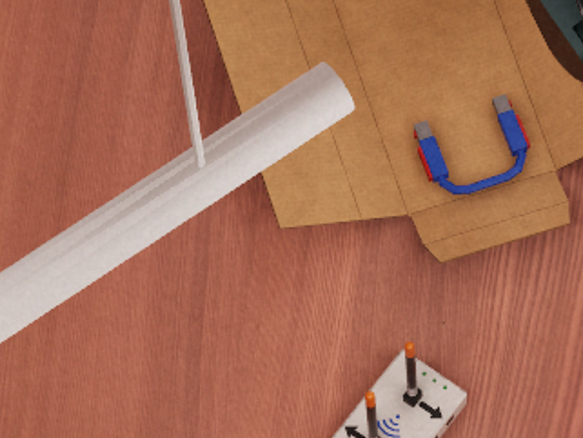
depth from camera for the spot at pixel (433, 6)
Report lengths in m. No need to be exact. Format: JSON

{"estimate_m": 4.5}

Quick one: depth of the cable connector located at (520, 140) (m)? No need to be exact. Format: JSON

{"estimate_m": 4.4}

I'd like the distance from the camera to the router located at (415, 389). Report lengths in m. No need to be exact. Format: JSON

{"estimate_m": 4.3}

How far back from the lens is the spot at pixel (427, 215) (m)? No need to be exact. Format: JSON

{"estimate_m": 4.4}

What's the range from the camera to the spot at pixel (29, 269) (m)? No need to be exact. Format: JSON

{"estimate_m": 2.7}

How big is the depth gap between the spot at pixel (322, 251) and the spot at pixel (202, 182) (m)? No need to be exact. Format: JSON

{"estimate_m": 1.6}

